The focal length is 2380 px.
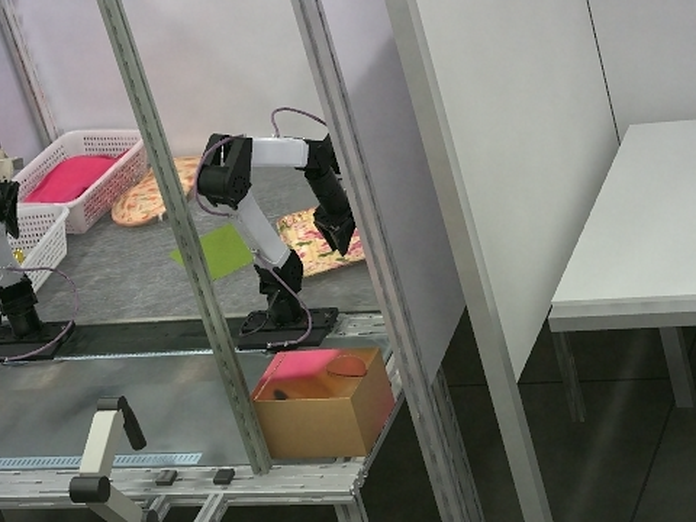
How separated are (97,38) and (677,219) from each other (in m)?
1.528

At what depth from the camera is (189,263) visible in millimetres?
4186

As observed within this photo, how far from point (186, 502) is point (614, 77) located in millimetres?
1446

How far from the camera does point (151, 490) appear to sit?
4459 mm

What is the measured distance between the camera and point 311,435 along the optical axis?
4366 millimetres

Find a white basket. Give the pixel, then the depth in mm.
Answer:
(77, 219), 5426 mm

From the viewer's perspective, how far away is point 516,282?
4.592 meters

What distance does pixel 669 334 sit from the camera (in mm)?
5518

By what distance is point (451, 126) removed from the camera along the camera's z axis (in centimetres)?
430.7

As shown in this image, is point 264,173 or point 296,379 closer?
point 296,379

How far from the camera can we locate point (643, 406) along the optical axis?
18.574 ft

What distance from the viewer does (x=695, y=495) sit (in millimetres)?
5305

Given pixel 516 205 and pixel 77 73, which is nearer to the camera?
pixel 516 205

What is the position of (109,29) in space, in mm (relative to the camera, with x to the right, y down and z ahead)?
(-398, -386, 3971)

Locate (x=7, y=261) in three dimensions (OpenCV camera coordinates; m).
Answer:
(-0.706, 0.002, 4.942)

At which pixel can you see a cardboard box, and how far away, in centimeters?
[308,411], 433.7 centimeters

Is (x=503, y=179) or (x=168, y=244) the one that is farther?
(x=168, y=244)

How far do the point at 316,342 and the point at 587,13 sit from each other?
978 mm

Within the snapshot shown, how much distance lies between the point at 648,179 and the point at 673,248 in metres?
0.313
